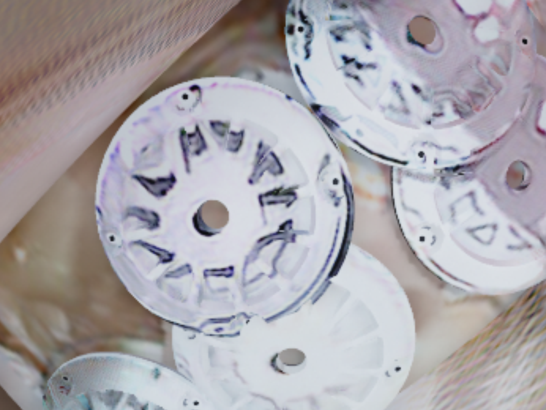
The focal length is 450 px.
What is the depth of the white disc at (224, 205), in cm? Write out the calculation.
True size ≈ 13.3 cm
Edge pixels: (174, 86), (273, 321)
Apparent size = √((273 − 174)² + (321 − 86)²) = 255 px
Distance from the camera = focal length × true size ÷ apparent size = 450 × 13.3 ÷ 255 = 23.5 cm
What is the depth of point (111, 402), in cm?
24.3
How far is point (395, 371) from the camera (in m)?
0.228
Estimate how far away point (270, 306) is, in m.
0.222
